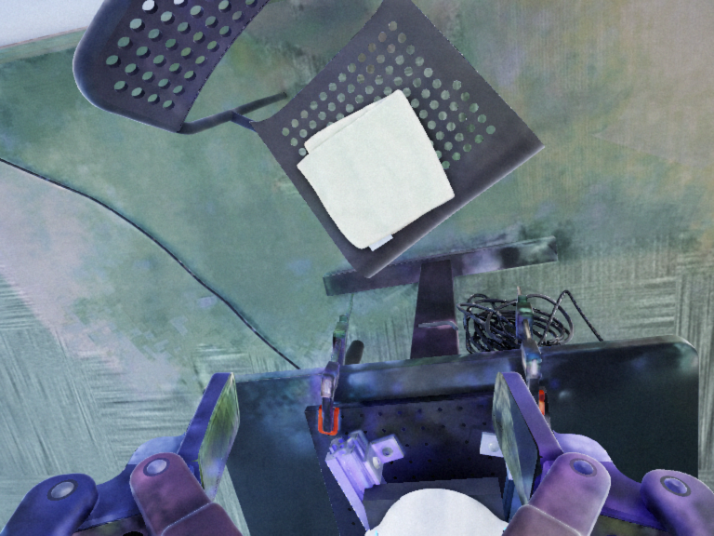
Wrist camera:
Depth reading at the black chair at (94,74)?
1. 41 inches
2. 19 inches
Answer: 2
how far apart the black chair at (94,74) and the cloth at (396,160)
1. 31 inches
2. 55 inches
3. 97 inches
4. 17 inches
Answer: 4
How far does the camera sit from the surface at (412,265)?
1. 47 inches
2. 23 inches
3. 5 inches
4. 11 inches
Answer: 1
